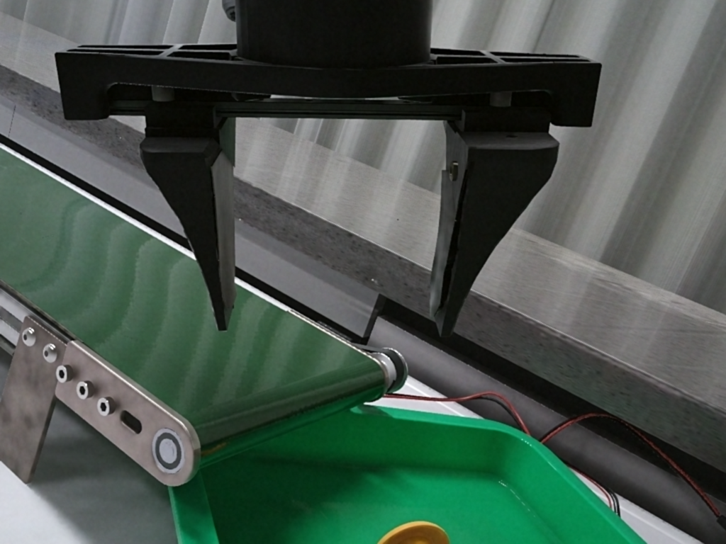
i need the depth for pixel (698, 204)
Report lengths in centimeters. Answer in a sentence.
Relative to the camera, pixel (698, 204) sits at a depth of 96.9 cm.

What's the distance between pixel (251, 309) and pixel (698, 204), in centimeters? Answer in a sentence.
The Euclidean distance from pixel (251, 309) to pixel (698, 204) measures 80.3 cm.

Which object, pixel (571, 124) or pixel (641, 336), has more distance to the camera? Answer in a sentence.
Of pixel (571, 124) and pixel (641, 336), the one with the larger depth is pixel (641, 336).

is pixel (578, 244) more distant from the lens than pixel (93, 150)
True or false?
True.

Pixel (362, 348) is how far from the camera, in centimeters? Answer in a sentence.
The depth of pixel (362, 348) is 39.7 cm.

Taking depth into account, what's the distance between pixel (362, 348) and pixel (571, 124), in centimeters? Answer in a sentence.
From pixel (362, 348) to pixel (571, 124) it is 22.0 cm.

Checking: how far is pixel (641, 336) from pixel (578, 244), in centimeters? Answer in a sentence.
The estimated distance from pixel (578, 244) to pixel (641, 336) is 50.4 cm.

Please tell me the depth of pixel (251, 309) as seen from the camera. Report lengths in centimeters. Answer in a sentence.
The distance from the camera to pixel (251, 309) is 38.8 cm.

